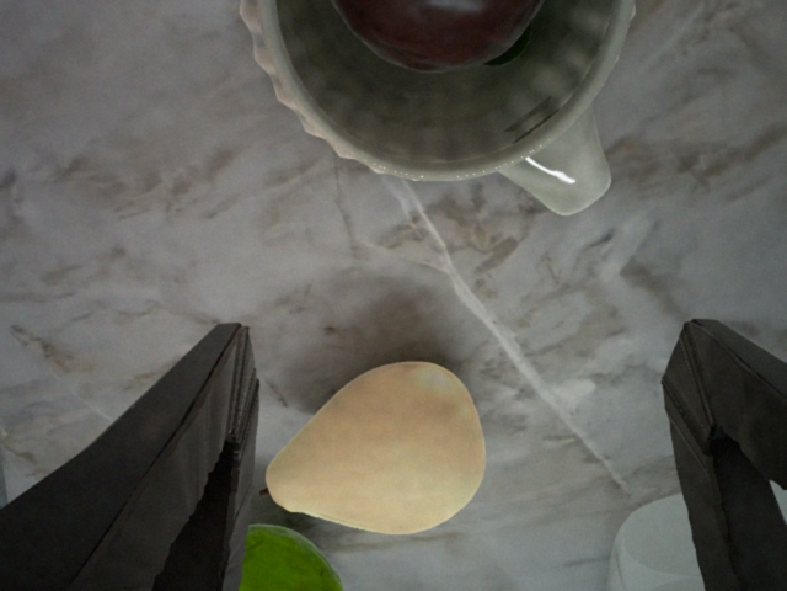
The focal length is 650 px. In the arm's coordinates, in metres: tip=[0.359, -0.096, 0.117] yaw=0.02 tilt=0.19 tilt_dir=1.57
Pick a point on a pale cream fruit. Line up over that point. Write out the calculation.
Pale cream fruit: pixel (364, 451)
Going straight down, the gripper lands at: (424, 101)
Gap right in the image ≈ -0.021 m
Gap up in the image ≈ -0.115 m
Image right, in the arm's axes = (cos(yaw), sin(yaw)) = (cos(0.02), sin(0.02)) = (1.000, 0.020)
Image up, in the arm's axes = (-sin(yaw), cos(yaw)) = (-0.020, 1.000)
Move = gap right · image right + gap up · image up = -0.021 · (1.000, 0.020) + (-0.115) · (-0.020, 1.000) = (-0.019, -0.115) m
Goal = tip + move = (0.359, -0.096) + (-0.019, -0.115) = (0.340, -0.211) m
Length of the move = √((-0.019)² + (-0.115)²) = 0.117 m
Lined up already (within 0.02 m)? 0.117 ≥ 0.02, so no
